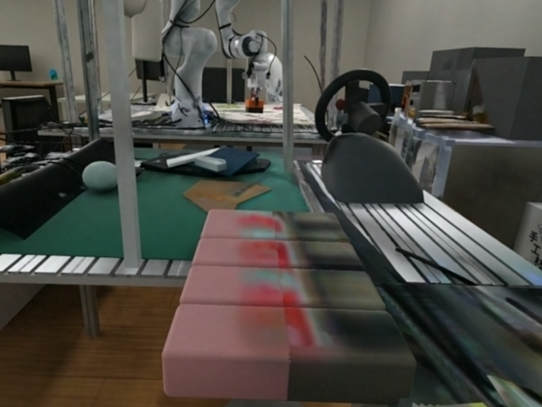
distance between the blue folder @ (236, 161) and the brown envelope @ (219, 192): 8.1 in
range to the small white box @ (210, 165): 40.3 in
measured distance the small white box @ (210, 165) to the spot at (347, 391): 30.1 in
Euclidean the spot at (161, 125)–the spot at (240, 114): 28.7 in
the blue folder @ (236, 161) to the brown envelope @ (219, 192) depth separation: 7.0 in
the spot at (70, 133) vs the spot at (240, 114) closest: the spot at (70, 133)
range the spot at (70, 133) to the spot at (505, 7): 105.6 in
depth at the spot at (347, 391): 13.8 in
